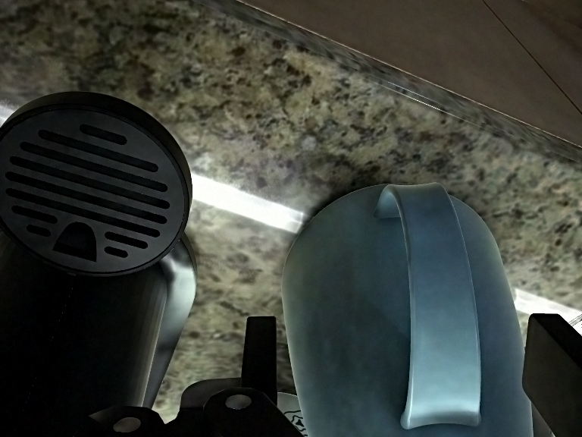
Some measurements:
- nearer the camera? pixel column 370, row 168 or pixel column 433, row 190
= pixel column 433, row 190
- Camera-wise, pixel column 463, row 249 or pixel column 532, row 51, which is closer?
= pixel column 463, row 249
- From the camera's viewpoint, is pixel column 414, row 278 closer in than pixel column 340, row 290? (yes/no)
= Yes
